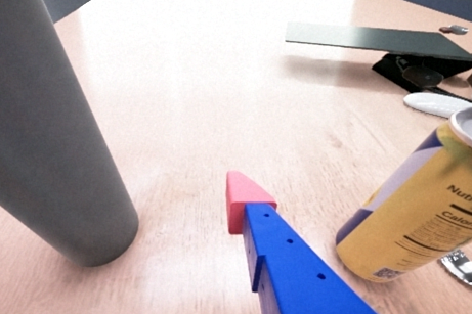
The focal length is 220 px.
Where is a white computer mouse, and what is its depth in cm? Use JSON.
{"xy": [440, 103], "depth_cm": 35.4}
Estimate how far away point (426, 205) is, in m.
0.12
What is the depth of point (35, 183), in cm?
11.3
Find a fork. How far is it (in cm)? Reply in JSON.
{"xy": [463, 268], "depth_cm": 19.4}
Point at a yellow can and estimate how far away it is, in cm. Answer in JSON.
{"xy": [471, 172], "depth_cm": 10.1}
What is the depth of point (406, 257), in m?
0.15
